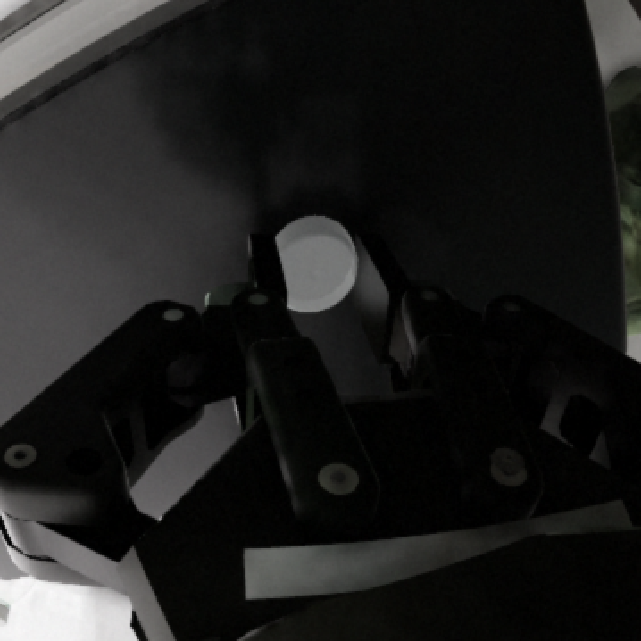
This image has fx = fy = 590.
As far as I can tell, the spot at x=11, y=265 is 16.3 cm from the camera.
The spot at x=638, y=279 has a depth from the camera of 42.3 cm.
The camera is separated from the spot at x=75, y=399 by 9.2 cm.
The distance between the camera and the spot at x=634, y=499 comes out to 8.5 cm.
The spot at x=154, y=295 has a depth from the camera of 18.0 cm.
